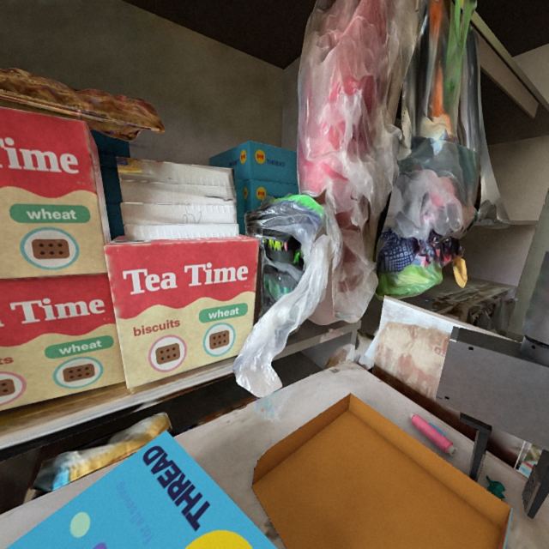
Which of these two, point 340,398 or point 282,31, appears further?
point 282,31

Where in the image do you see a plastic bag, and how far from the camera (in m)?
(397, 265), 0.520 m

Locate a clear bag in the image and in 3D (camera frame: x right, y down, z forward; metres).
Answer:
[276,227], at (0.003, -0.070, 0.347)

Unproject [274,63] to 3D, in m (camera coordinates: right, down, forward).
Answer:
(0.001, -0.577, 0.631)

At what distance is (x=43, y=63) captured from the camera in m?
0.422

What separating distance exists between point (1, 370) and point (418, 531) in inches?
17.79

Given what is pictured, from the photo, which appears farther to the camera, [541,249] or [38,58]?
[541,249]

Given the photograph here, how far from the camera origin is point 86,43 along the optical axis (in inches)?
17.52

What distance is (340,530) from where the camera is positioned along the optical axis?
23.5 cm

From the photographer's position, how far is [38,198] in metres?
0.215

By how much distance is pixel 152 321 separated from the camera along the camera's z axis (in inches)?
11.20

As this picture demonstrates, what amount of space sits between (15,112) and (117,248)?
131 mm

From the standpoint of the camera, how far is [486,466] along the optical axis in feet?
0.991

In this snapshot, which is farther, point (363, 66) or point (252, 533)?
point (363, 66)

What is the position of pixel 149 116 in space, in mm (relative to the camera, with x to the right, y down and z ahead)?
(-145, -183, 268)

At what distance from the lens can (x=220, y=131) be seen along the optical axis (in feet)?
2.005

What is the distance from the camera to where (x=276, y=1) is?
447 mm

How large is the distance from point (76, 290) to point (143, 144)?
16.94 inches

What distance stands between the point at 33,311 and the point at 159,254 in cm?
13.1
